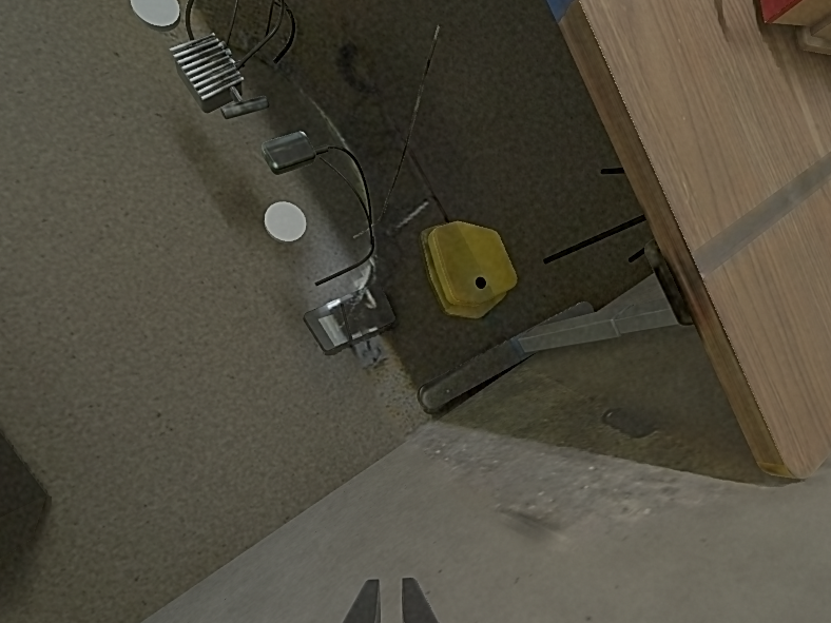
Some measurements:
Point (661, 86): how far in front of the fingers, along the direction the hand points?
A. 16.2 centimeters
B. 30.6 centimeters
B

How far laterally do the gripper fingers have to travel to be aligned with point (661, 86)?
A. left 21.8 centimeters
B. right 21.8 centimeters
B

